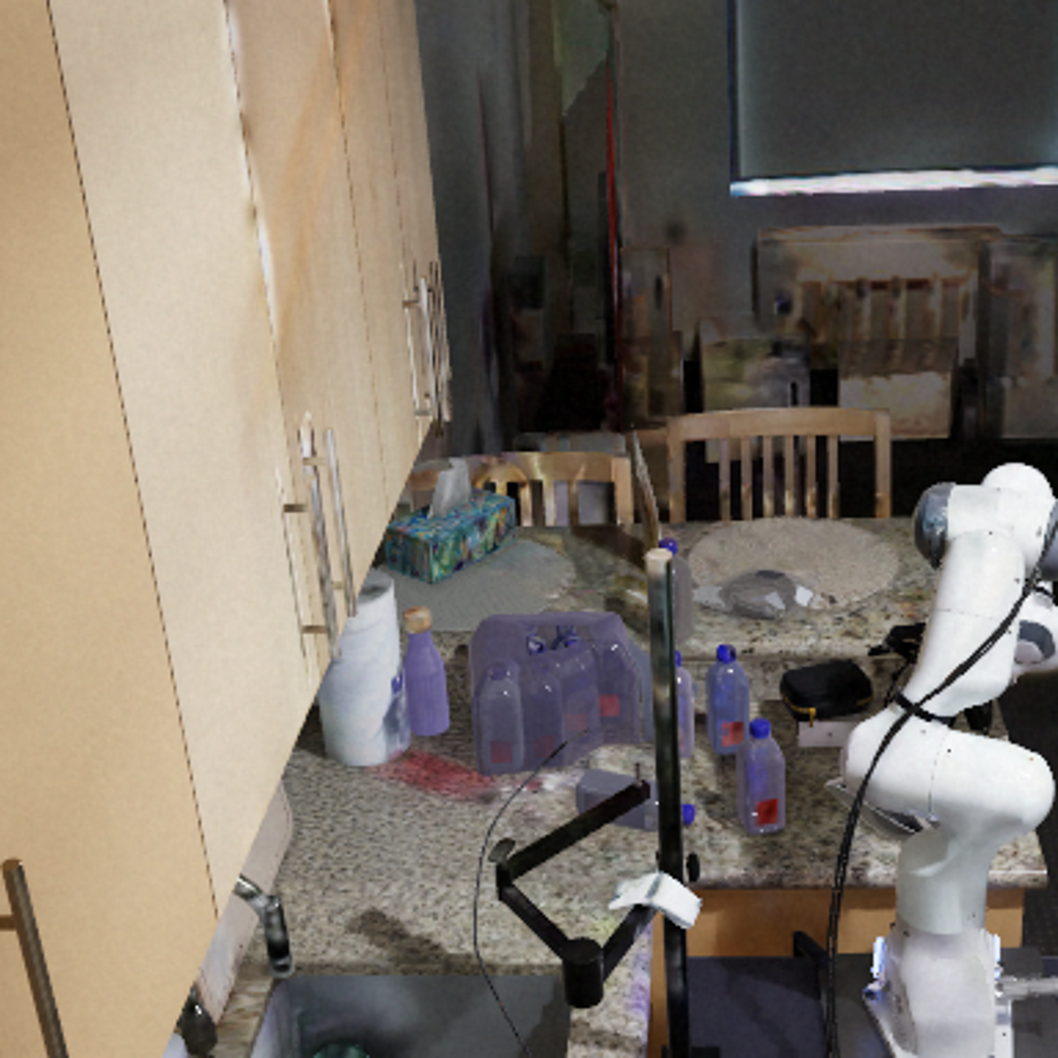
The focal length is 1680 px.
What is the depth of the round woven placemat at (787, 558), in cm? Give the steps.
Actual size ≈ 37.4 cm
Edges: (697, 543), (892, 576)
Size in pixels = √((892 − 697)² + (576 − 543)²) = 198 px
Distance = focal length × actual size ÷ size in pixels = 1680 × 37.4 ÷ 198 = 317.3 cm
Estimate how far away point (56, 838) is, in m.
1.093
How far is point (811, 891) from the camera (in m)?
2.444
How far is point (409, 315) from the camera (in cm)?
232.5
